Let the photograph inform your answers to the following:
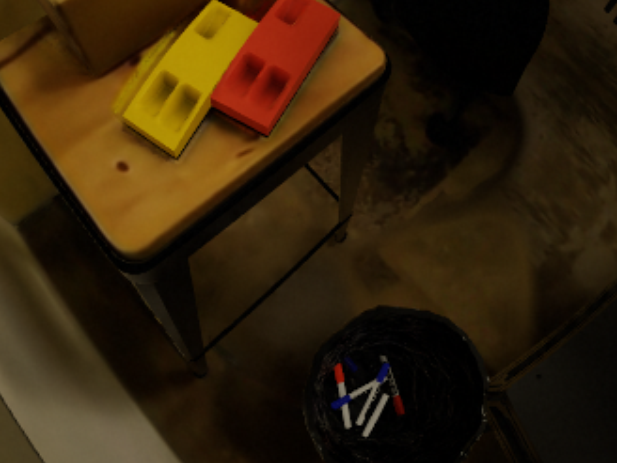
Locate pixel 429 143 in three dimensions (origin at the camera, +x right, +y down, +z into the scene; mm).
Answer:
(298, -204, 1297)

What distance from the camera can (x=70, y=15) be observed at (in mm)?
387

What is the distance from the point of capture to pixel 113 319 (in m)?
1.117

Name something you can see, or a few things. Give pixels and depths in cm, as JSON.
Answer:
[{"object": "black bin", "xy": [424, 343], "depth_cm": 95.9}, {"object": "red eraser", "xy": [277, 44], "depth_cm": 45.0}, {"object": "yellow eraser", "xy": [162, 95], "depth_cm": 44.7}, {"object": "chair", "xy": [126, 204], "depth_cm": 43.0}]

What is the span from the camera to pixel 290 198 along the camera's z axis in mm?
1229

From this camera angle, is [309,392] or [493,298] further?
[493,298]

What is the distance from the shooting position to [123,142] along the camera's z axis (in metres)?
0.444

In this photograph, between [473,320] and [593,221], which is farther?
[593,221]

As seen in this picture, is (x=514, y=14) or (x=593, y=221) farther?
(x=593, y=221)

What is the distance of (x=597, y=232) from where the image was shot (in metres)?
1.268

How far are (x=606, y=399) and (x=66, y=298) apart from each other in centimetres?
107.2

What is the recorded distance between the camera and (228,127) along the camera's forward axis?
456 millimetres

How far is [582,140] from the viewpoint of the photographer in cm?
133.9

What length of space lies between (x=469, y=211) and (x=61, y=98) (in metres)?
1.011

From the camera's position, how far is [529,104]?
53.38 inches

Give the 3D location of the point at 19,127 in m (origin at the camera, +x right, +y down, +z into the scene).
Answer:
(-0.268, -0.091, 0.450)

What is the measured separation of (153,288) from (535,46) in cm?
106.3

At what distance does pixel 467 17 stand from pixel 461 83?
0.192 meters
